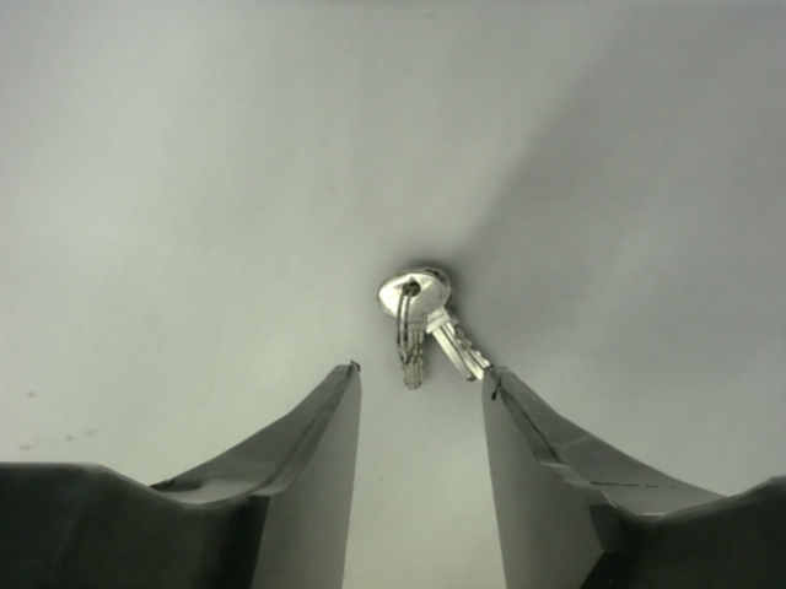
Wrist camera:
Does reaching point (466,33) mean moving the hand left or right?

That's right.

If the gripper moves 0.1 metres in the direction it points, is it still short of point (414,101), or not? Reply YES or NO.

NO

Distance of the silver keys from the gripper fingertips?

approx 0.038 metres

